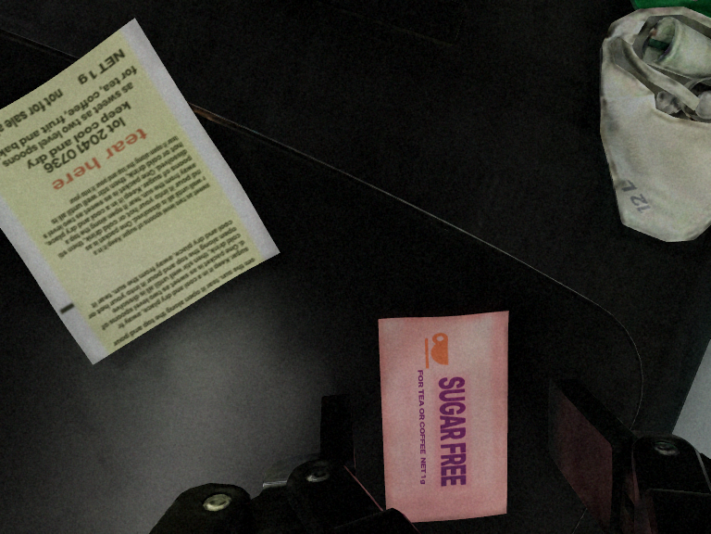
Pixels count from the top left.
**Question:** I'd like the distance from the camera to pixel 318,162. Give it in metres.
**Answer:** 0.162 metres

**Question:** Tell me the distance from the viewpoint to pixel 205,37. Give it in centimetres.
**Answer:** 108.4 centimetres

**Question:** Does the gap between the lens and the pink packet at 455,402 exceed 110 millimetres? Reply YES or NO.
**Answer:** YES

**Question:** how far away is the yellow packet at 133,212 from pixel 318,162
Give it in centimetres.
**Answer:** 4.8 centimetres

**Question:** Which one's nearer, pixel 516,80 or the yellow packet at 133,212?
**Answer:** the yellow packet at 133,212

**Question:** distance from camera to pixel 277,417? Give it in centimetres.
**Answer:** 17.5 centimetres

